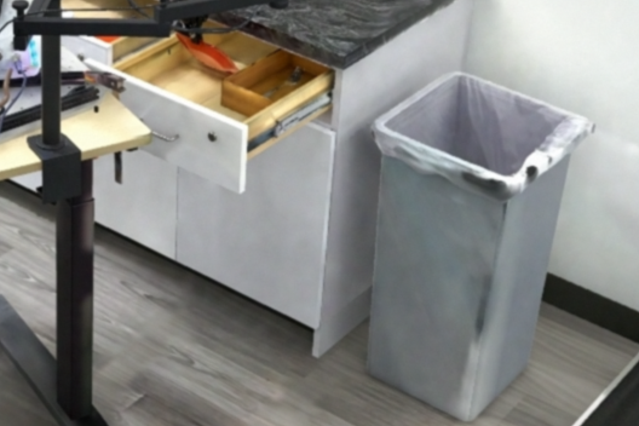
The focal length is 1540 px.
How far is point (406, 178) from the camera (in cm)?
344.8
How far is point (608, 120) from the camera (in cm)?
376.5
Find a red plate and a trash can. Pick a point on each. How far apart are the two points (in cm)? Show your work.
Red plate: pixel (219, 62), depth ≈ 348.8 cm
Trash can: pixel (481, 190), depth ≈ 331.6 cm
Difference across the image ≈ 64.0 cm
Depth difference = 348.8 - 331.6 = 17.2 cm
Distance = √(difference across the image² + depth difference²) = √(64.0² + 17.2²) = 66.3 cm
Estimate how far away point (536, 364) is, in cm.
385.7
